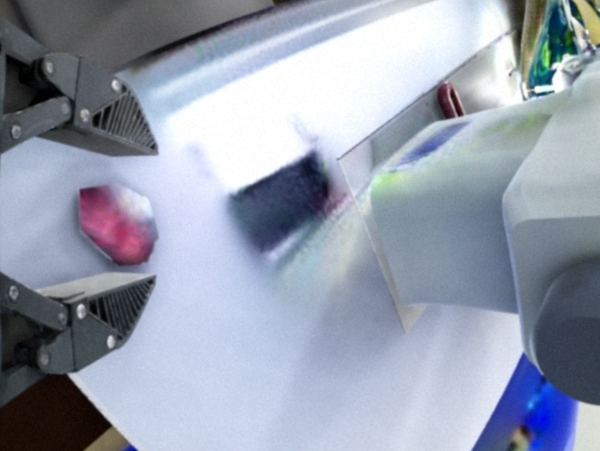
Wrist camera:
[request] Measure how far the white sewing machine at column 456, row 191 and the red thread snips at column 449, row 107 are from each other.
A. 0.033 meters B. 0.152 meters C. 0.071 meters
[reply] B
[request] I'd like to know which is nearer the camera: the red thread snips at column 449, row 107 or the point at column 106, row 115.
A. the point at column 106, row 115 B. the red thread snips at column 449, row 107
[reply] A
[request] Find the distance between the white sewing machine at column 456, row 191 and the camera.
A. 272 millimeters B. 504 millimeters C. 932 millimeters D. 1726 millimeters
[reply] A
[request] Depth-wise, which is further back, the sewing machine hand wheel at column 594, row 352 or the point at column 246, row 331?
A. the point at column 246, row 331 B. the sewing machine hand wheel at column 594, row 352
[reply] A
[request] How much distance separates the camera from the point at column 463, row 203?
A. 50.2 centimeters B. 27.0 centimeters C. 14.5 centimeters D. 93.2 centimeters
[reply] B
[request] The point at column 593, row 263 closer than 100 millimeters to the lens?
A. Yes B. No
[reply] B
